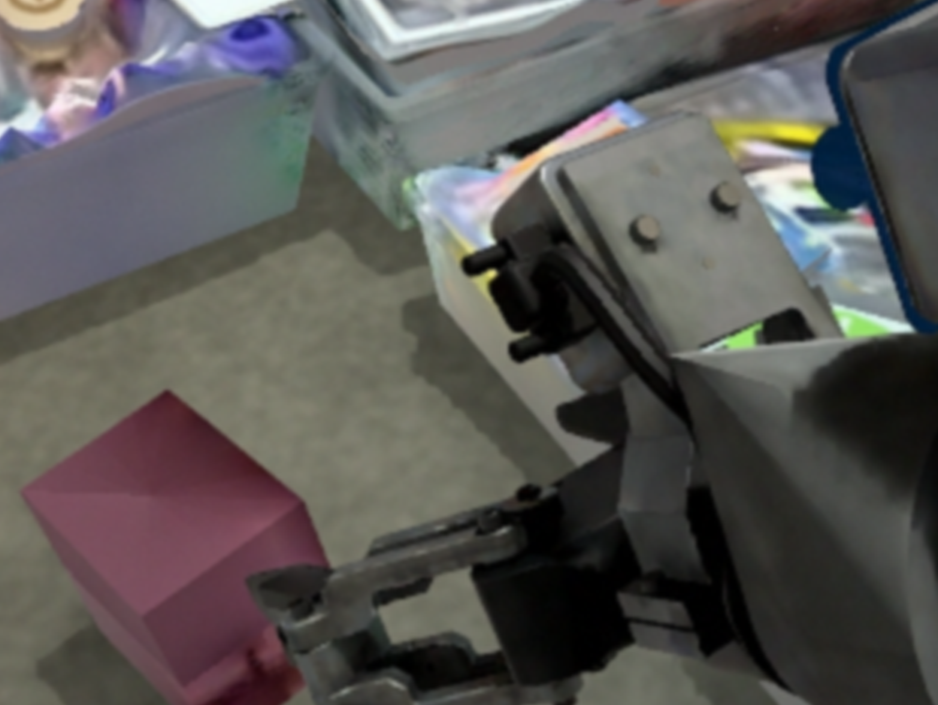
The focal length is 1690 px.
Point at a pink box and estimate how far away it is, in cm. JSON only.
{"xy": [177, 609], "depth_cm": 48.6}
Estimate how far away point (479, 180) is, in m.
0.613
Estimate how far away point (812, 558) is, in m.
0.257
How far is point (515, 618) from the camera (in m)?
0.326
